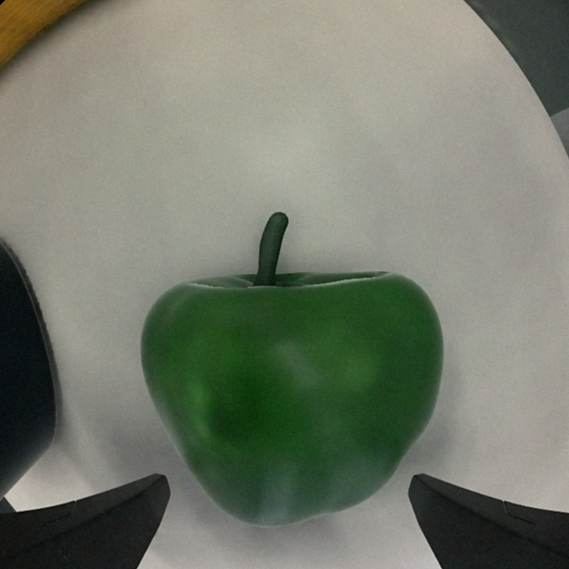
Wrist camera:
[request] What's the depth to the green bell pepper near column 294, row 435?
[reply] 0.046 metres.
[request] Next, the distance between the point at column 61, row 385 and the point at column 452, row 170.
[reply] 0.224 metres.
[request] I'd like the distance from the camera to the point at column 191, row 162.
[reply] 0.104 metres.
[request] Can you tell me which is farther away, the point at column 222, row 131 or the point at column 190, row 537?
[reply] The point at column 190, row 537.
[request] depth of the point at column 380, row 263
[reply] 0.105 metres.
[request] Find the depth of the point at column 61, row 385.
[reply] 0.116 metres.
